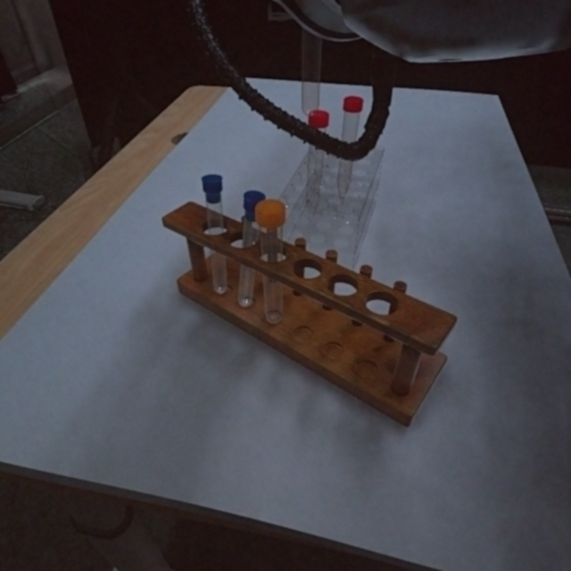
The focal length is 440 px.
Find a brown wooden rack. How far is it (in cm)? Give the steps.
Pixel: (351, 356)
Endpoints: (167, 214), (439, 375)
Apparent size = √((439 − 167)² + (375 − 214)²) = 316 px
True size ≈ 25.1 cm
Depth = focal length × true size ÷ apparent size = 440 × 25.1 ÷ 316 = 34.9 cm
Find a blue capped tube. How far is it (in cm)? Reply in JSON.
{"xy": [244, 282], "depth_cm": 36.1}
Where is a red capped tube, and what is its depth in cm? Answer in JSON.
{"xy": [348, 117], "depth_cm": 45.8}
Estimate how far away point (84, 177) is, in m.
1.788
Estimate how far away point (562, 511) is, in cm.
27.2
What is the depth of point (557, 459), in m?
0.298
